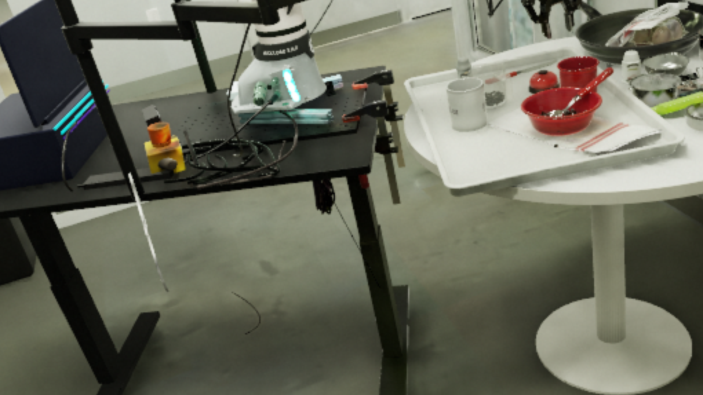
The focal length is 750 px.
Operator: Depth of the point at column 306, row 351 minus depth of the red bowl at column 569, row 127 (cm)?
Robot: 75 centimeters
Operator: Depth of the point at column 219, row 281 minus depth of the white tray at column 461, row 168 (cm)?
Robot: 120 centimeters
Operator: Depth of the white napkin at column 605, row 141 minus depth of the point at column 262, row 2 (cm)?
Robot: 44 centimeters
Operator: Depth of the point at column 171, row 98 minus depth of the steel bowl at column 673, row 59 (cm)?
Robot: 33 centimeters
Operator: Depth of the point at column 476, row 267 minus depth of the point at column 619, row 375 (cm)?
Robot: 58 centimeters
Operator: Estimate how far from the lens the white cloth at column 648, row 18 is. [cm]
Robot: 181 centimeters
Operator: Work out how far the point at column 254, row 152 is from the camera's viewpoint. [cm]
Robot: 157 centimeters
